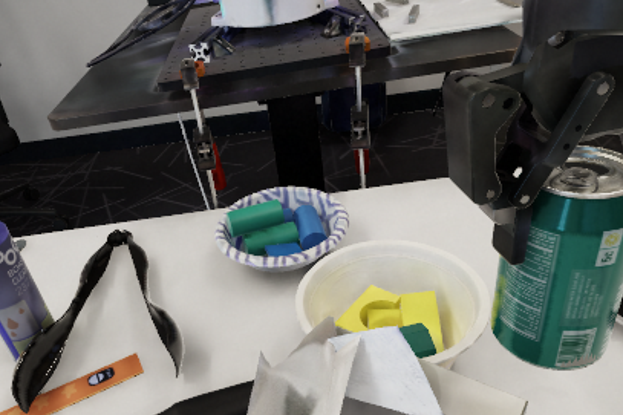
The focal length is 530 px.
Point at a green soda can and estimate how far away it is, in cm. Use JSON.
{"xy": [593, 225], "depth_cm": 25.0}
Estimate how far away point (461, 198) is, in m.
0.640
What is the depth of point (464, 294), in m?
0.439
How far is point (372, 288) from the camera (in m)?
0.474
